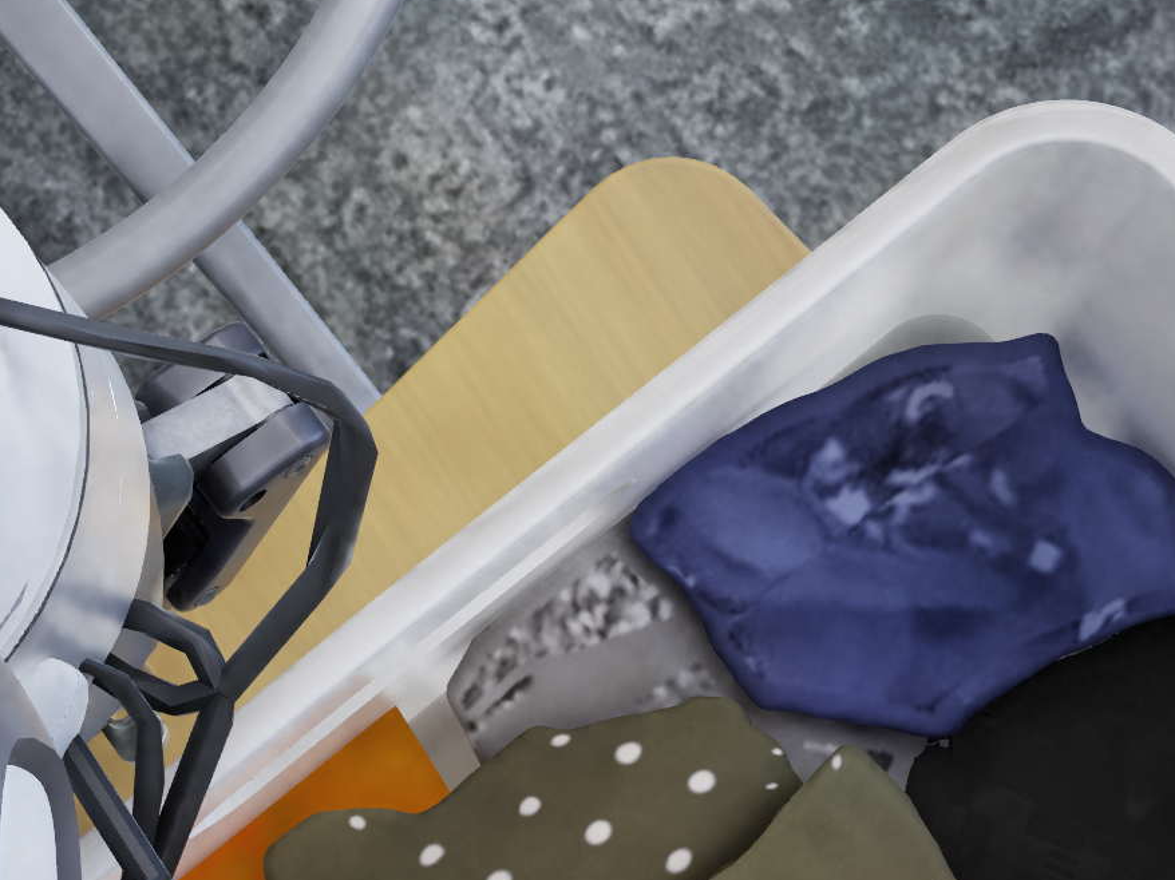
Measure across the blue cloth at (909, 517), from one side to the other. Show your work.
True span ≈ 6.6 cm
Opposite edges: (838, 381), (1002, 695)
Span in the image = √((1002 - 838)² + (695 - 381)²) = 354 px
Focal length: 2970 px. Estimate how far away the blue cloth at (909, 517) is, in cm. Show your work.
Depth = focal length × true span / span in the image = 2970 × 6.6 / 354 = 55.4 cm
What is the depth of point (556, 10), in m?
1.338
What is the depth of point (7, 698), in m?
0.304
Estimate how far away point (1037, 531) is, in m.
0.563
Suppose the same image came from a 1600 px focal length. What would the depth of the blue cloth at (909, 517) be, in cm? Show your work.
Depth = focal length × true span / span in the image = 1600 × 6.6 / 354 = 29.8 cm
